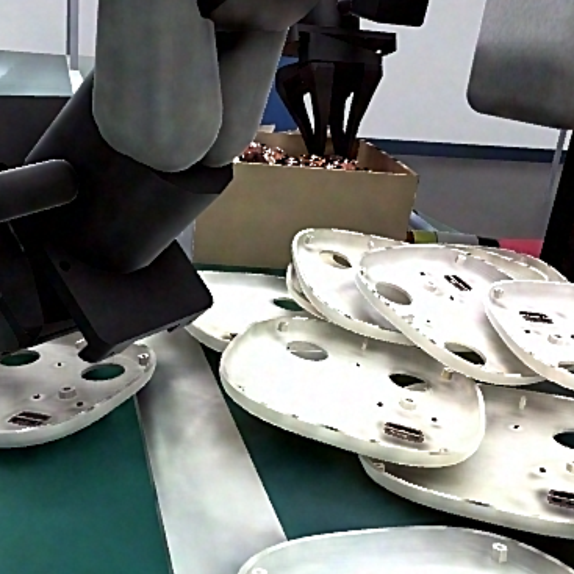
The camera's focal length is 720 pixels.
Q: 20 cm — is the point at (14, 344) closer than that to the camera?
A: nope
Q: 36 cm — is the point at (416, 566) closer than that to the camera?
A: yep
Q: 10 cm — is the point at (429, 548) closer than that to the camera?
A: nope
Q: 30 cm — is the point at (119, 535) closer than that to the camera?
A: yep
